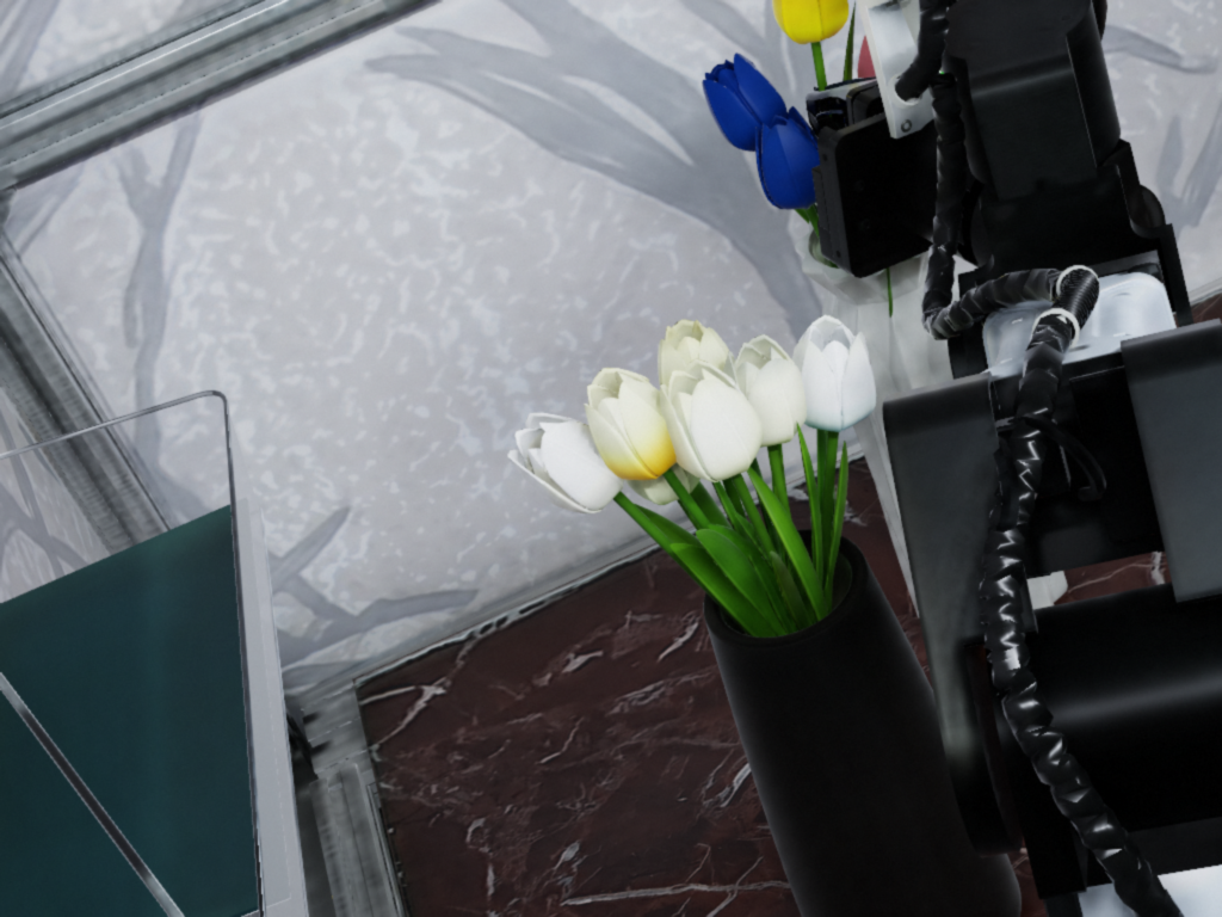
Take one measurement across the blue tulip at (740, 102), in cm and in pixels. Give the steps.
Real span: about 3.1 cm
Edge pixels: (716, 124), (767, 79)
Span in the image = sqrt((767 - 716)^2 + (124 - 79)^2) = 68 px
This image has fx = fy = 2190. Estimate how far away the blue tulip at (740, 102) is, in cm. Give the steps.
Depth = focal length * real span / span in the image = 2190 * 3.1 / 68 = 99.8 cm
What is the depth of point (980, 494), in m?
0.56
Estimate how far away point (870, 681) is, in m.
0.87
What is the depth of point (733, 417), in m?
0.81
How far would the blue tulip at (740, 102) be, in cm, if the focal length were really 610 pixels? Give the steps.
Depth = focal length * real span / span in the image = 610 * 3.1 / 68 = 27.8 cm
